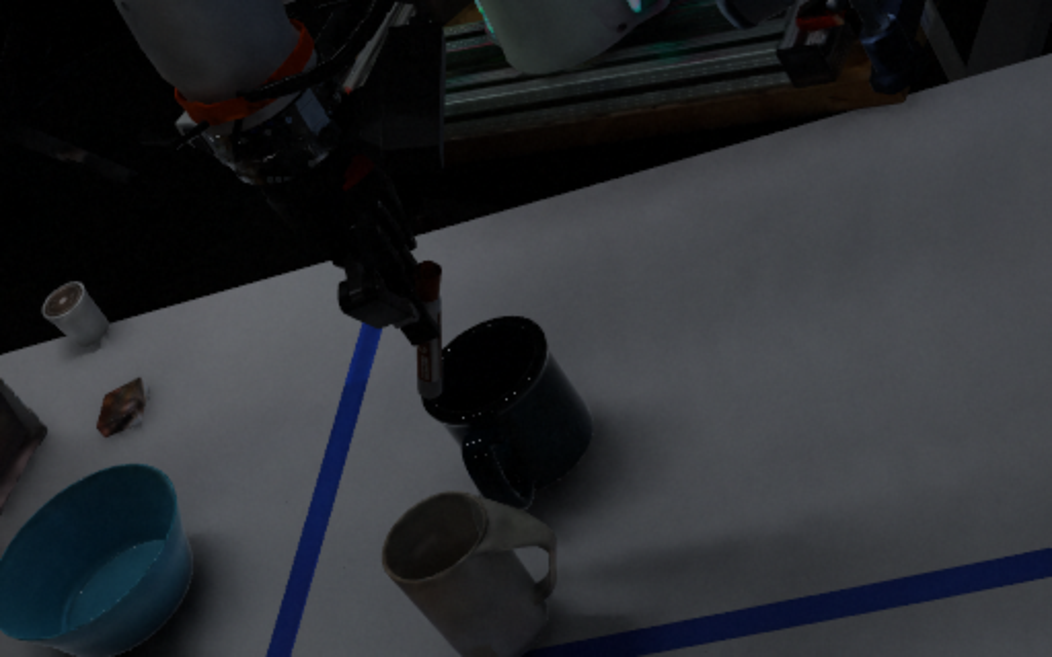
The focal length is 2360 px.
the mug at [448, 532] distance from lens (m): 1.66
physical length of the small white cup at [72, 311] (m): 0.06
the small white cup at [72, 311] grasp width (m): 0.04
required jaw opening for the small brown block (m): 0.05
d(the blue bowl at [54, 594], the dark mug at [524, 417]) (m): 0.46
